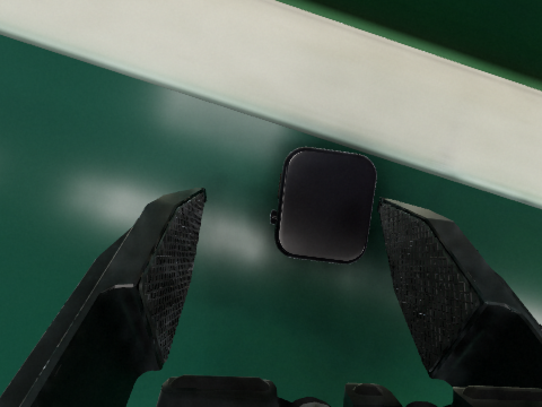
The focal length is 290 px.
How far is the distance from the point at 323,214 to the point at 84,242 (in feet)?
0.346

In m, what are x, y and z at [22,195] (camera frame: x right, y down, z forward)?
(-0.108, -0.004, 0.130)

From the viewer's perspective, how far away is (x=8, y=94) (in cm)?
12.8

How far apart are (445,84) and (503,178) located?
5.0cm

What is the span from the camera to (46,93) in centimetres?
12.8

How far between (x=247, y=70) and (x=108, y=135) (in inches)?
2.63

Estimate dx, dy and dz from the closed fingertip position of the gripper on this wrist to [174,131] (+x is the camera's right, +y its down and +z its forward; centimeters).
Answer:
(-4.9, -2.9, 2.6)

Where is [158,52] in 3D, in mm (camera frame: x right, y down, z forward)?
(-49, -65, 128)

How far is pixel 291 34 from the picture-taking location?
0.128 m

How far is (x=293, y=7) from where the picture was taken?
0.128 m

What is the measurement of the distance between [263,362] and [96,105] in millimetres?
136

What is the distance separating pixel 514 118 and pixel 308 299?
0.124 meters

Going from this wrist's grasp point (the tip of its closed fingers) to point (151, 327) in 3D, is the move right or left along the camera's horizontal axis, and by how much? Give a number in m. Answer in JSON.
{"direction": "left", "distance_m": 0.030}

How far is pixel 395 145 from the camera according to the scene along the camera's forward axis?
13.0 cm

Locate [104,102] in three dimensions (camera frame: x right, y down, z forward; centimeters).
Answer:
(-7.2, -4.4, 12.9)

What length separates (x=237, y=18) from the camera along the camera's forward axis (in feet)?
0.418

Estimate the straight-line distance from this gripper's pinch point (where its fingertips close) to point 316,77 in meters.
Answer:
0.061

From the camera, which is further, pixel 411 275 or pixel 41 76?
pixel 41 76

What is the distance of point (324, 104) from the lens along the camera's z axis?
0.425 ft

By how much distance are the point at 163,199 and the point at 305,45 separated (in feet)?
0.313

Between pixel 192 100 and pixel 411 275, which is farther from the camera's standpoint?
pixel 192 100

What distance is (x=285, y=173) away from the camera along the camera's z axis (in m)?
0.119

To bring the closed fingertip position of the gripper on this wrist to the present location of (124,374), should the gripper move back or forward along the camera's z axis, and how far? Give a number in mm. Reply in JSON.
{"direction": "back", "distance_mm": 44}

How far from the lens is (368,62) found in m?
0.129
